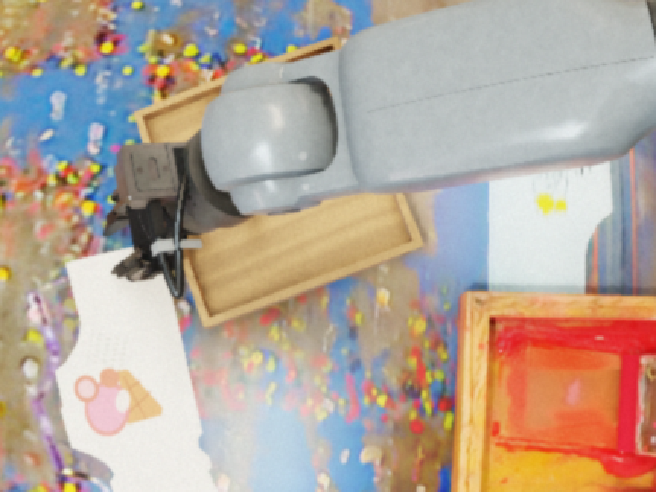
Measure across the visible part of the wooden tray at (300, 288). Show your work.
Actual span ≈ 23.0 cm
Endpoints: (203, 325), (423, 242)
Span in the image = sqrt((423 - 203)^2 + (325 - 242)^2) = 235 px
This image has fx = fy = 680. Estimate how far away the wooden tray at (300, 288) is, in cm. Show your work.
Depth = focal length * actual span / span in the image = 680 * 23.0 / 235 = 66.6 cm
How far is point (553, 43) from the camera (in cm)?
31.4
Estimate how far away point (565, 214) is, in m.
0.681
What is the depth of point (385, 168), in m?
0.367
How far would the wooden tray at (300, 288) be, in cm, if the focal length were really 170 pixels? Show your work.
Depth = focal length * actual span / span in the image = 170 * 23.0 / 235 = 16.6 cm
